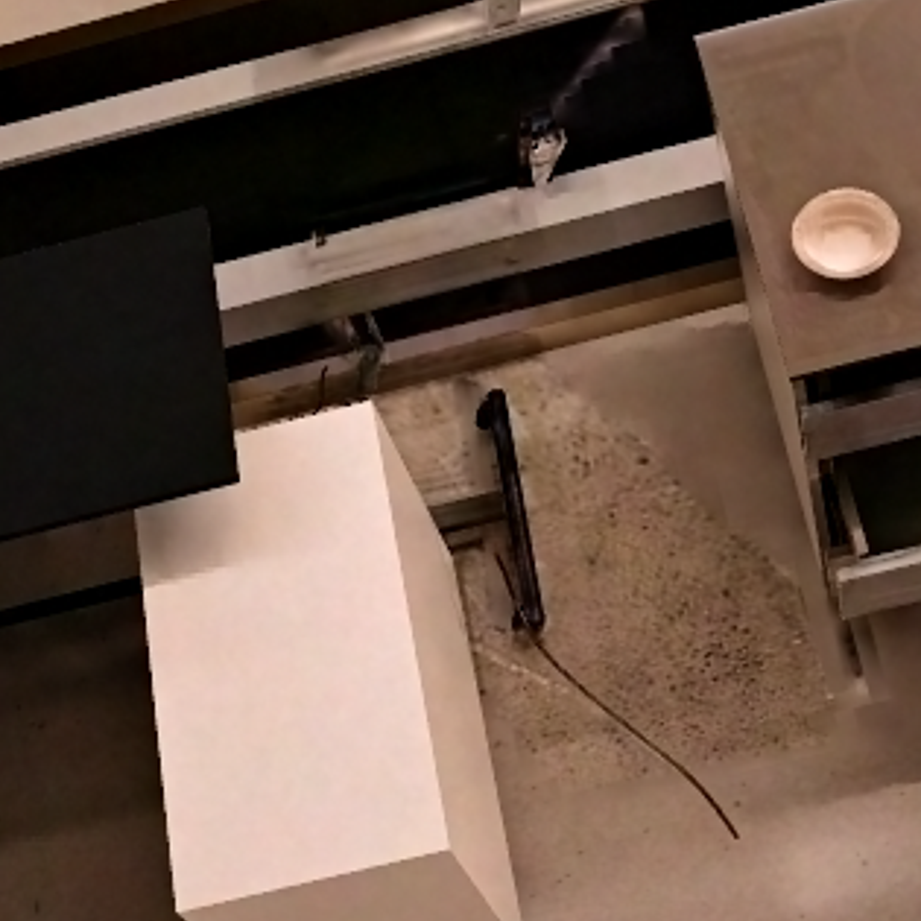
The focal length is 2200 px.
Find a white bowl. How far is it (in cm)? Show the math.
Location: (840, 226)
Opposite edges: (793, 233), (899, 233)
Apparent size = 899 − 793 = 106 px
Real size ≈ 14.9 cm
Distance from the camera = focal length × real size ÷ apparent size = 2200 × 14.9 ÷ 106 = 309.2 cm
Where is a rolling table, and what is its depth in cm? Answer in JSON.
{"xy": [100, 352], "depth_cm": 339.2}
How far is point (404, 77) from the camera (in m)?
3.61
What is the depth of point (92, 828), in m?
3.86
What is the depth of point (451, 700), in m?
3.50
